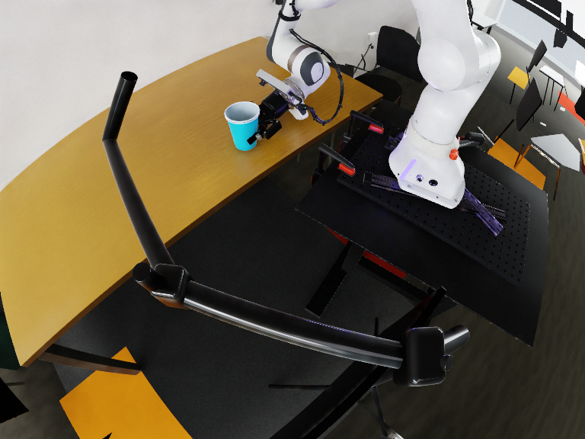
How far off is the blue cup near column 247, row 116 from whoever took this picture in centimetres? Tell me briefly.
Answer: Estimated at 79.9 centimetres.
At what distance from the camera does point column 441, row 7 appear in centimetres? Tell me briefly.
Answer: Somewhere near 34.8 centimetres.
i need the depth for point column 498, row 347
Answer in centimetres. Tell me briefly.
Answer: I'd estimate 117.1 centimetres.
